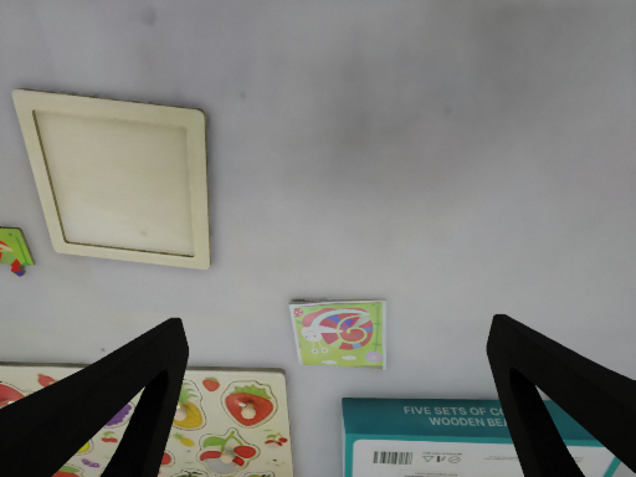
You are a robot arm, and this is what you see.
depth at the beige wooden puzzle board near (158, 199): 245 millimetres.
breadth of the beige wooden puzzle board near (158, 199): 107 millimetres.
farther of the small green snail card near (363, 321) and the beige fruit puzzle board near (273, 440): The beige fruit puzzle board.
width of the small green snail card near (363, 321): 68 millimetres.
